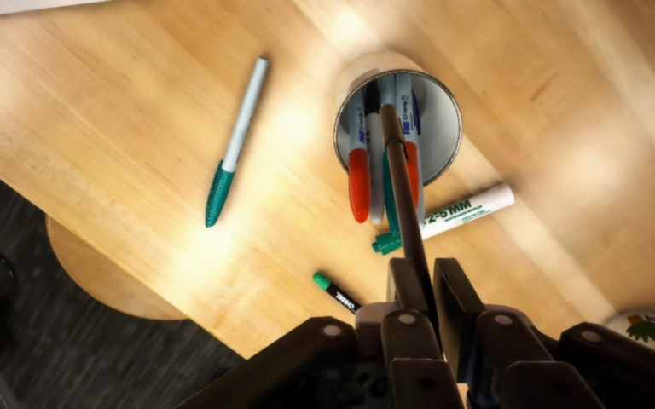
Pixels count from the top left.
(1) Robot self-check: advance 0.12 m in gripper direction; still short of the white green pen at column 242, row 116? (Y/N)
Solution: Y
(2) How far laterally do the gripper fingers have to travel to be aligned with the white green pen at column 242, row 116? Tell me briefly.
Solution: It comes to 0.094 m to the left.
(3) The gripper should point straight at the white orange-red pen at column 357, row 129. How far must it move in each in-plane direction? Tell me briefly.
Solution: Adjust 0.013 m to the left and 0.024 m up.
(4) What lateral offset do the fingertips have to make up to be aligned with the green marker at column 339, row 296? Tell me briefly.
Solution: Should be 0.022 m to the left.
(5) how far forward must the claw go to be level with the green marker at column 339, row 296
Tell me briefly.
Solution: 0.243 m.
